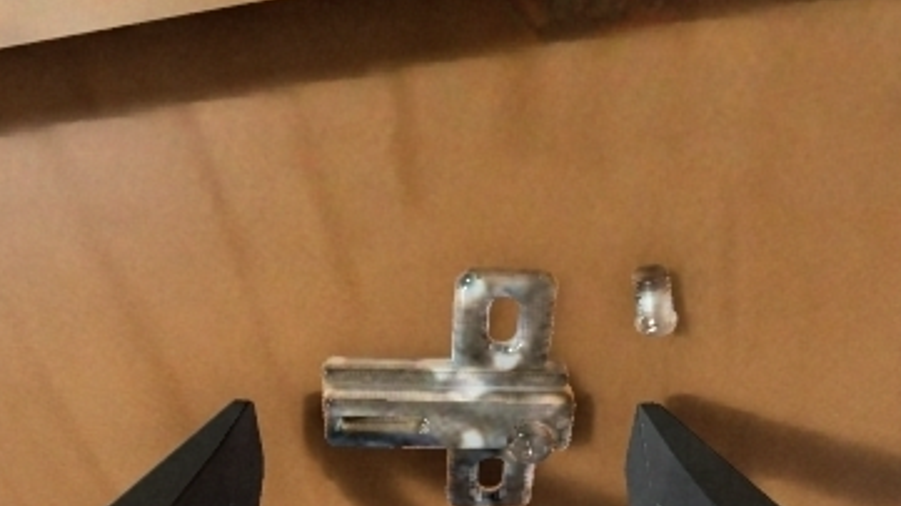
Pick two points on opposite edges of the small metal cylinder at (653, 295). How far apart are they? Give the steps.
Physical size ≈ 1.0 cm
Edge pixels: (651, 264), (656, 336)
Size in the image = √((656 − 651)² + (336 − 264)²) = 72 px
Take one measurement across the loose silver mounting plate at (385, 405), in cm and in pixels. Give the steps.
Physical size ≈ 3.8 cm
Edge pixels: (321, 388), (570, 388)
Size in the image = 570 − 321 = 249 px
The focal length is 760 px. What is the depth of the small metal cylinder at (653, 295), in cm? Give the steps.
Depth = focal length × physical size / size in the image = 760 × 1.0 / 72 = 10.6 cm
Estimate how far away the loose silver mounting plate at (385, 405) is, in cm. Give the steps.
Depth = focal length × physical size / size in the image = 760 × 3.8 / 249 = 11.6 cm
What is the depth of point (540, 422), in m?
0.115
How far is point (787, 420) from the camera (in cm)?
12.4
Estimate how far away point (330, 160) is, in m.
0.099
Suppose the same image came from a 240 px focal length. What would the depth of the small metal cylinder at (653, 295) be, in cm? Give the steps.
Depth = focal length × physical size / size in the image = 240 × 1.0 / 72 = 3.3 cm
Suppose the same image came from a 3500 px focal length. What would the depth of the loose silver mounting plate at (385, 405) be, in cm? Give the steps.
Depth = focal length × physical size / size in the image = 3500 × 3.8 / 249 = 53.4 cm
